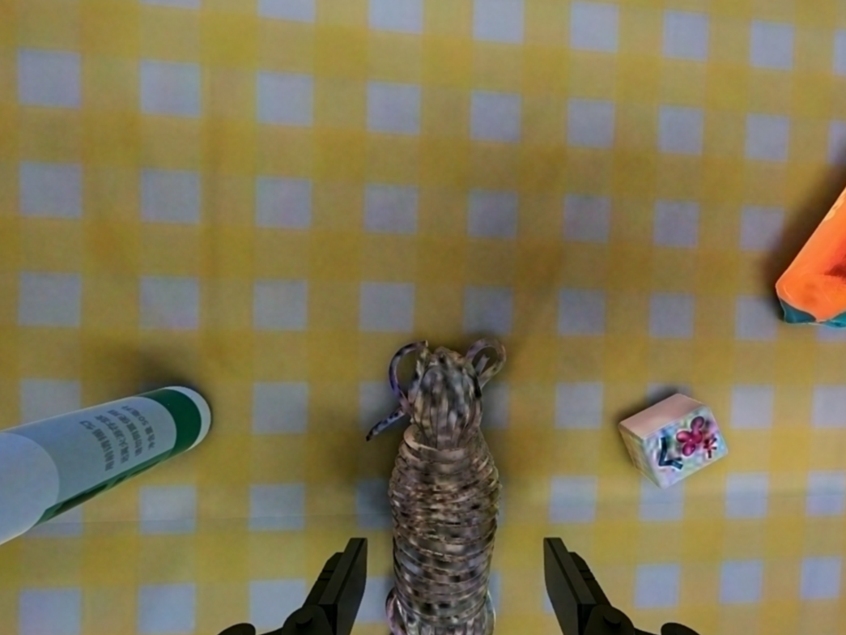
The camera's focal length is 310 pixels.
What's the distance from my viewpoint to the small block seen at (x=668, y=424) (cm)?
Looks like 16.1 cm.
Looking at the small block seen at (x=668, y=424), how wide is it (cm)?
Approximately 4.7 cm.
